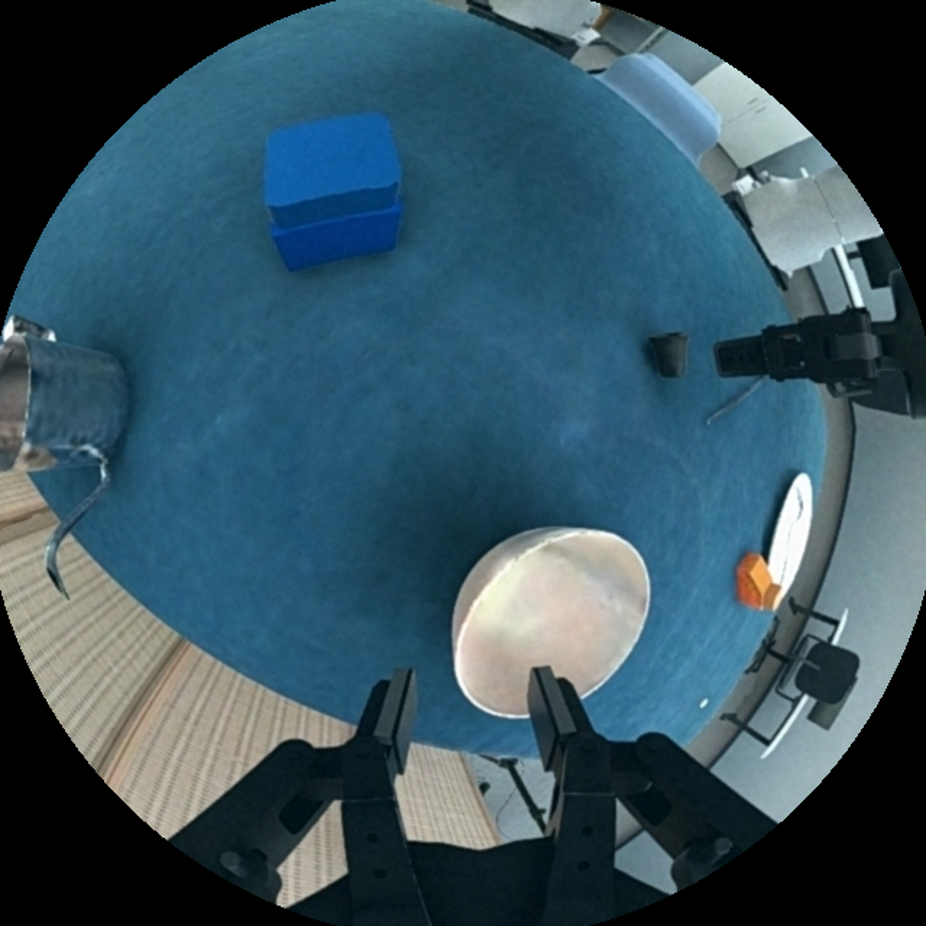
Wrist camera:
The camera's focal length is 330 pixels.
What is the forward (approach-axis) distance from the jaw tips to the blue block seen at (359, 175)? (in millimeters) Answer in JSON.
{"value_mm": 11}
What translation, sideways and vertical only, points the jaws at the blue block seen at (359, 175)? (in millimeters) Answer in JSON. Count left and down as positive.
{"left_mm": 47, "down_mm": -207}
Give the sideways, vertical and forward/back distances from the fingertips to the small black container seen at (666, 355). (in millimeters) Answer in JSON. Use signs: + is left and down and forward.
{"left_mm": -140, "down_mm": -155, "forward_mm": 104}
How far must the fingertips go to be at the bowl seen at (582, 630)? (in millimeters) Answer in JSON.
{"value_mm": 121}
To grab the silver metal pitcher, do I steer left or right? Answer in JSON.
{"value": "left"}
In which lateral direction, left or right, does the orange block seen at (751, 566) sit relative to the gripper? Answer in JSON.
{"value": "right"}
